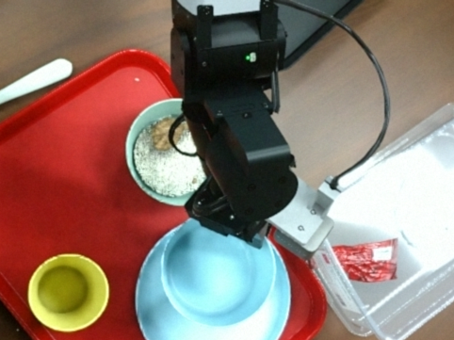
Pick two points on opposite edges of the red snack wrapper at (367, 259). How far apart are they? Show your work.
Actual size ≈ 5.0 cm
Edges: (365, 243), (370, 282)
Size in the image = √((370 − 365)² + (282 − 243)²) = 39 px
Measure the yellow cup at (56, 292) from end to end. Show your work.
Actual size ≈ 7.6 cm
Edges: (28, 292), (108, 292)
Size in the image = 108 − 28 = 80 px
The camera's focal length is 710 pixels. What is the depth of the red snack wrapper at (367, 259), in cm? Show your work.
Distance = focal length × actual size / size in the image = 710 × 5.0 / 39 = 91.0 cm
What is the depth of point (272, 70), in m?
0.562
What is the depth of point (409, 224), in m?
0.924
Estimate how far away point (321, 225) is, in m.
0.651
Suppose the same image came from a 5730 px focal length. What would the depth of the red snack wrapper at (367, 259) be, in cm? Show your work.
Distance = focal length × actual size / size in the image = 5730 × 5.0 / 39 = 734.6 cm
